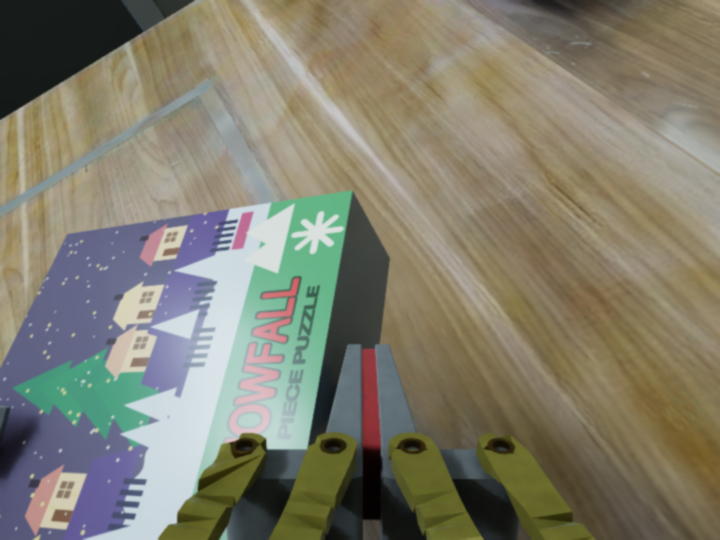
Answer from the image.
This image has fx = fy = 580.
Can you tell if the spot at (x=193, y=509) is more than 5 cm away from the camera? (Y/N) Y
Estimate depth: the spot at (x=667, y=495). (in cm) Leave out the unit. 28.7
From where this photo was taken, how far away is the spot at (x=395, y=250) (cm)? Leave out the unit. 43.3
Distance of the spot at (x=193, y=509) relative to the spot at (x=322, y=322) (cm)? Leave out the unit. 9.2
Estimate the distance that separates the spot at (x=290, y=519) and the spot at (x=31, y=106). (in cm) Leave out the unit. 85.6
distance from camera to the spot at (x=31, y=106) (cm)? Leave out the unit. 79.2
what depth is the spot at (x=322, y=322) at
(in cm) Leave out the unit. 19.4
